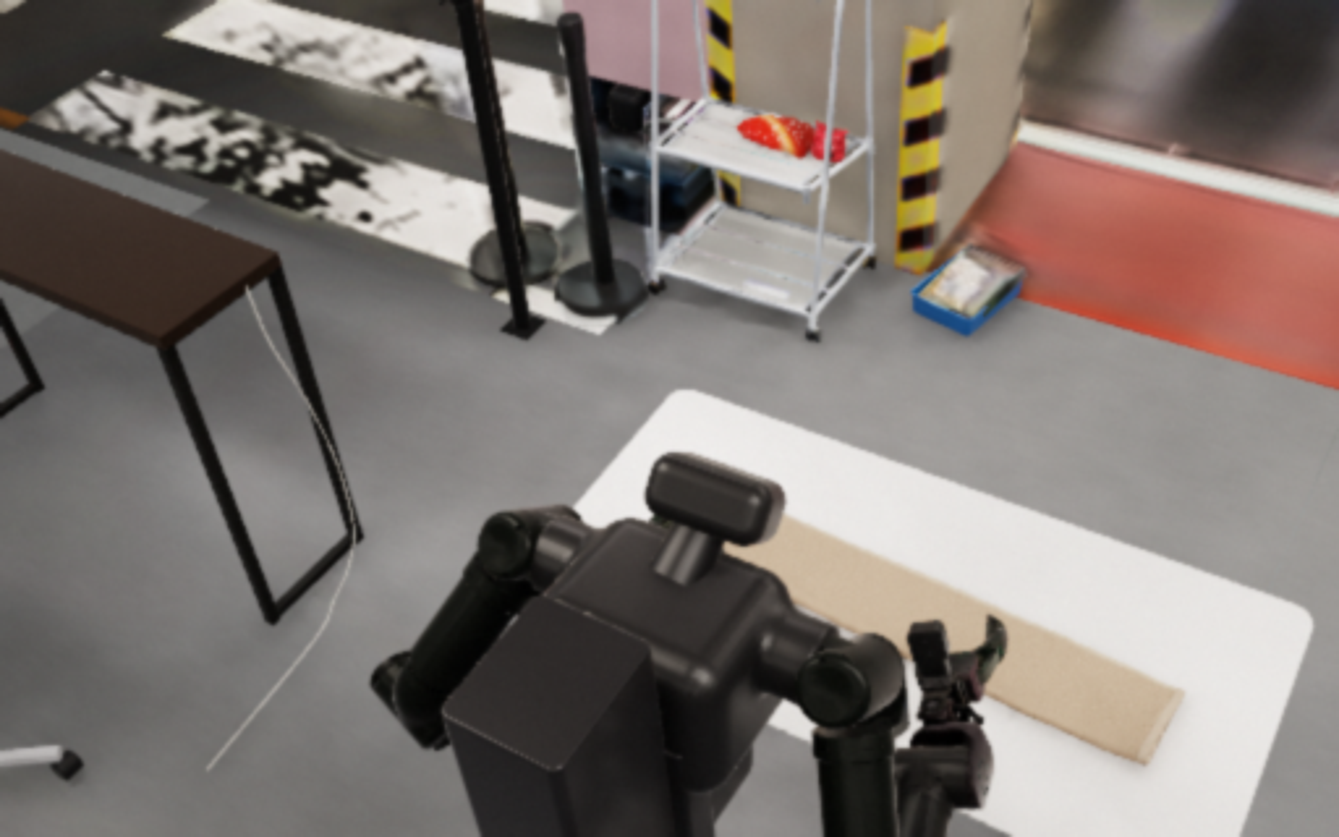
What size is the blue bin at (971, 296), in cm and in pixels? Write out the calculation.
Physical size ~ 27.4 cm
Edge pixels: (931, 320), (1004, 259)
Size in the image = sqrt((1004 - 931)**2 + (320 - 259)**2) = 95 px
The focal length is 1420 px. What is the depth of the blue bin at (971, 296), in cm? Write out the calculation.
Distance from the camera = focal length * physical size / size in the image = 1420 * 27.4 / 95 = 409.6 cm
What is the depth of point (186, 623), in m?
3.463
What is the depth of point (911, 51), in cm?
380.4
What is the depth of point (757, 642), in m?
1.578
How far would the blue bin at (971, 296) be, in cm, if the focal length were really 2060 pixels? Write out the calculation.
Distance from the camera = focal length * physical size / size in the image = 2060 * 27.4 / 95 = 594.1 cm
